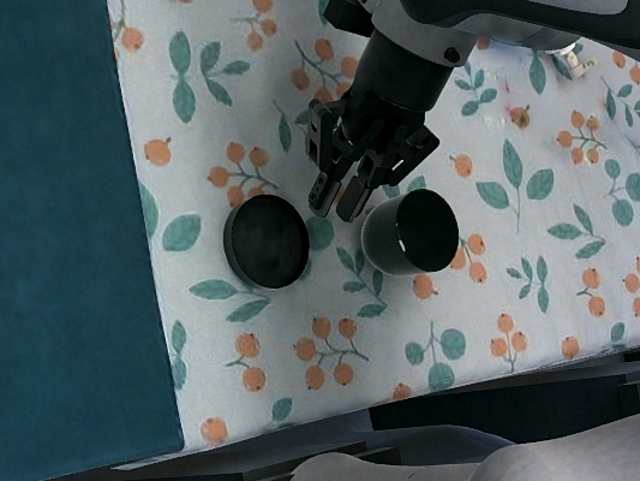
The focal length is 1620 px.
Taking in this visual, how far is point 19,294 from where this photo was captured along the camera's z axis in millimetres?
1296

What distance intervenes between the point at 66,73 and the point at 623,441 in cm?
56.4

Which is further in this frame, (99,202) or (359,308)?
(359,308)

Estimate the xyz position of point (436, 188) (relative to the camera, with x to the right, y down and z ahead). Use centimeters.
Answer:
(11.4, -5.1, 158.3)

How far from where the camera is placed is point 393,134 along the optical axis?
1.39m

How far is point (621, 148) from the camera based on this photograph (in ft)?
5.75

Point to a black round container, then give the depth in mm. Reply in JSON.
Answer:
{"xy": [431, 245], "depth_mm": 1521}

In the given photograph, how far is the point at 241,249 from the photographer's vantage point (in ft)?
4.68

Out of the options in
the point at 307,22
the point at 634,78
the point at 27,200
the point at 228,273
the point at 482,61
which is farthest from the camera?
the point at 634,78

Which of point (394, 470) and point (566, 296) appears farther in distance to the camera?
point (566, 296)

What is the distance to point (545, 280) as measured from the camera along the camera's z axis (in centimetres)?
165.2

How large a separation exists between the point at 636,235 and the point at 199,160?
55.7 cm

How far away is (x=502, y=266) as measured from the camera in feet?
5.31

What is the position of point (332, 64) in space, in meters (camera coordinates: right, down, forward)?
(0.011, -0.166, 1.527)

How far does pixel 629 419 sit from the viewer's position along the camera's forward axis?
3.644ft

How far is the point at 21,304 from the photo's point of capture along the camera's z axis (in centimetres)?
129.5

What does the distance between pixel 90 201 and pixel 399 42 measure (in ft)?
0.94

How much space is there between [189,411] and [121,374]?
7.0 centimetres
